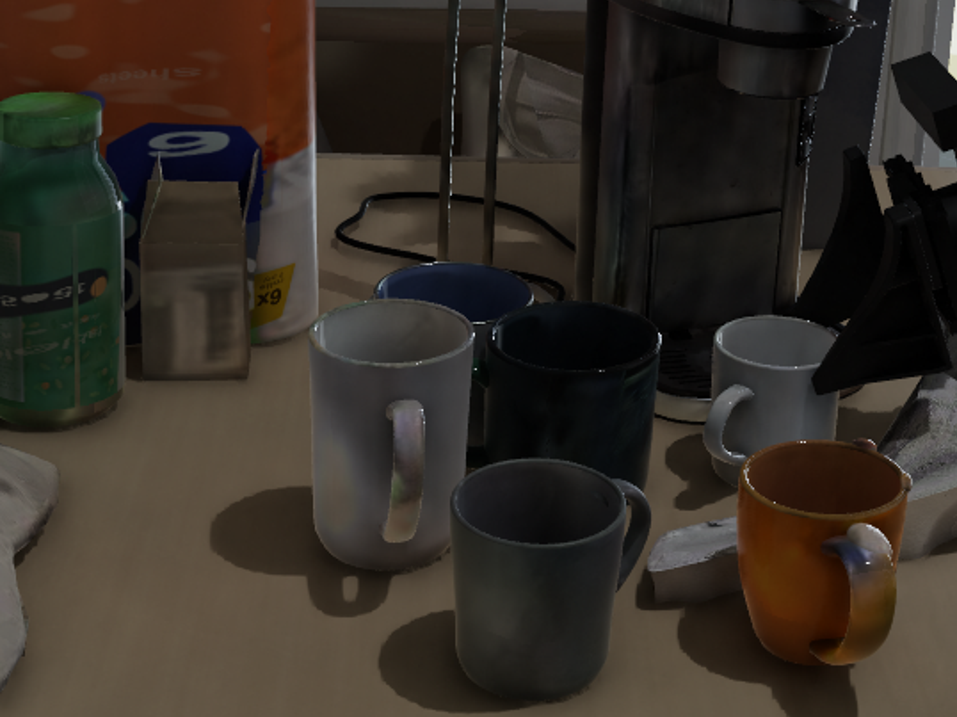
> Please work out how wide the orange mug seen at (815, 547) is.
approximately 8 cm
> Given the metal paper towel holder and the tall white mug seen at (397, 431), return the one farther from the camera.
the metal paper towel holder
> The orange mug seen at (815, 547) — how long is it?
approximately 12 cm
